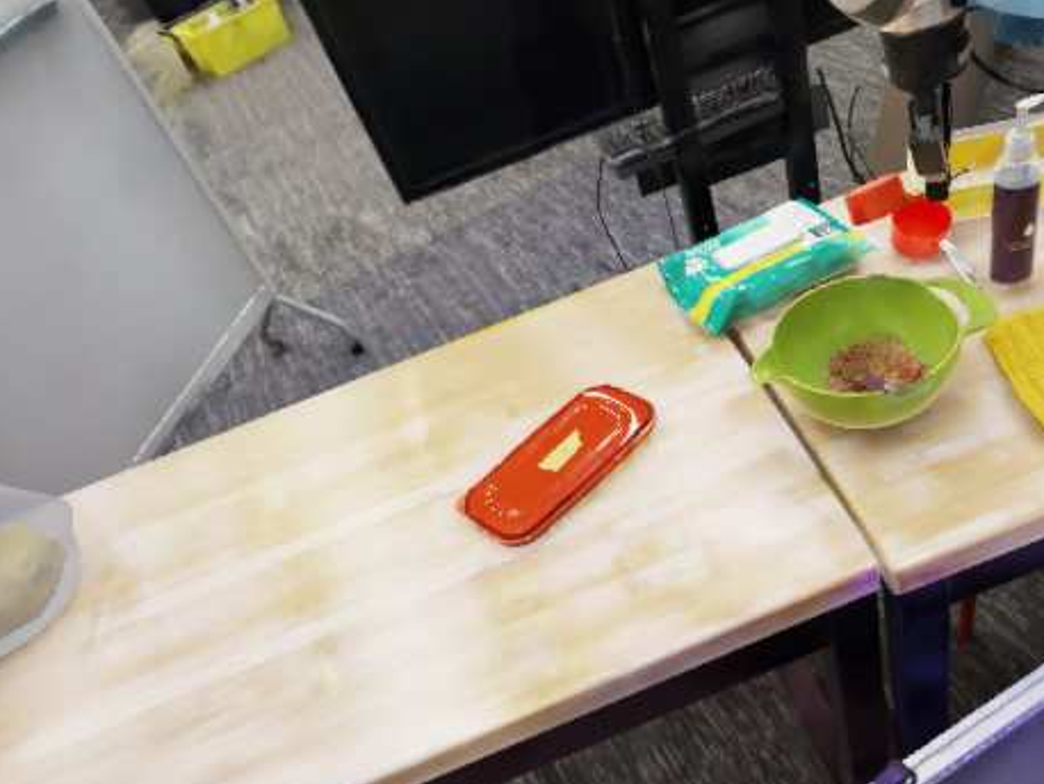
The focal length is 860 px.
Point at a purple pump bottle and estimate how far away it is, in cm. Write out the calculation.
Position in the image: (1024, 194)
Opposite edges: (1006, 289), (1027, 98)
Apparent size = sqrt((1027 - 1006)^2 + (289 - 98)^2) = 192 px
True size: about 21.1 cm
Depth = focal length * true size / apparent size = 860 * 21.1 / 192 = 94.5 cm
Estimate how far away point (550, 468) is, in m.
0.950
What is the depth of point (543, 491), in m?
0.929
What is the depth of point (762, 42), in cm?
180.5
